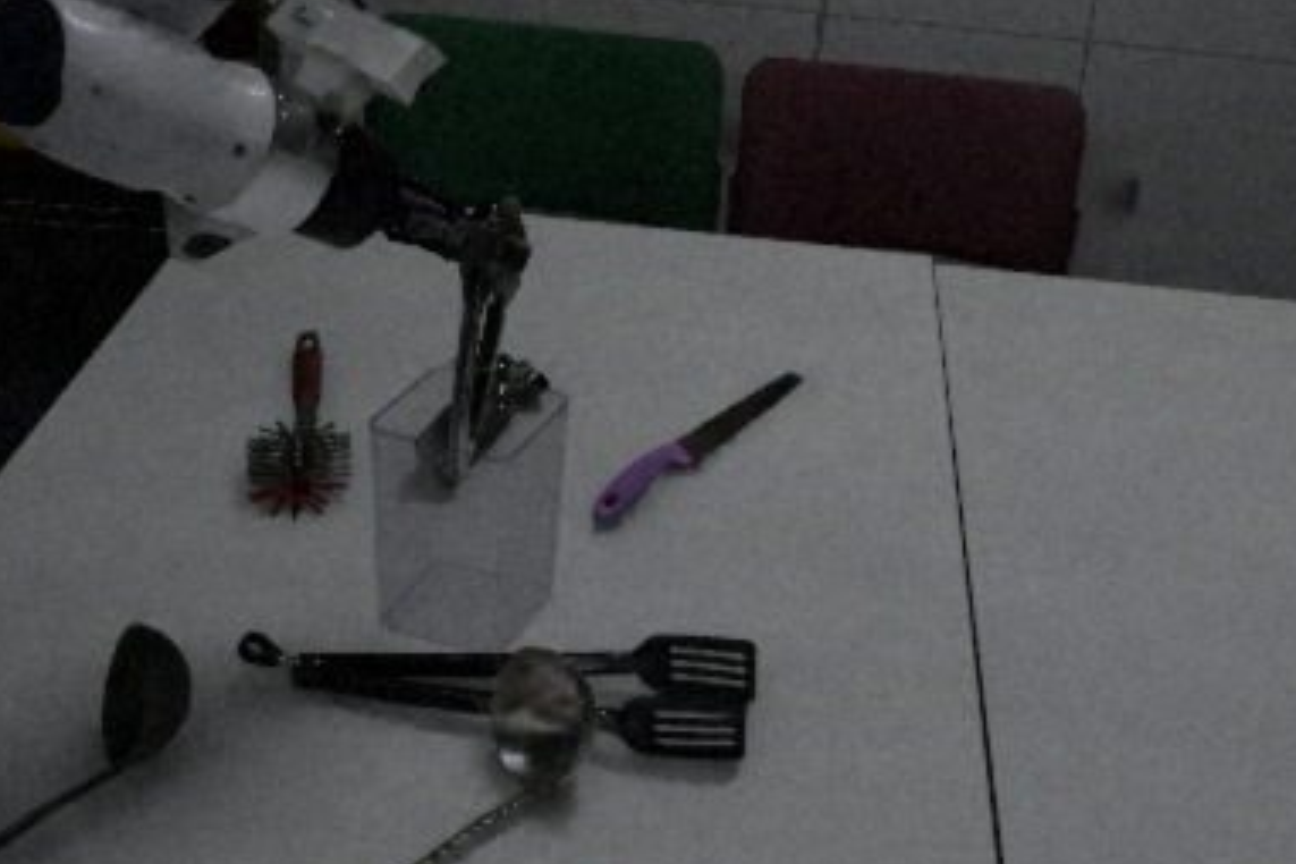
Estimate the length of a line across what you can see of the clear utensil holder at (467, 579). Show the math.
Physical size ~ 13.3 cm
Opposite edges: (374, 501), (560, 517)
Apparent size = sqrt((560 - 374)**2 + (517 - 501)**2) = 187 px
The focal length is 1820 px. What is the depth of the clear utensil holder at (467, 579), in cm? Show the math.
Depth = focal length * physical size / apparent size = 1820 * 13.3 / 187 = 129.4 cm
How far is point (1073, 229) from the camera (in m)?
2.511
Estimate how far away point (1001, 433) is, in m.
1.655
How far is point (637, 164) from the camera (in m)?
2.496
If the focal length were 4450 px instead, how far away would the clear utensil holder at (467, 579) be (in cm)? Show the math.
Depth = focal length * physical size / apparent size = 4450 * 13.3 / 187 = 316.5 cm
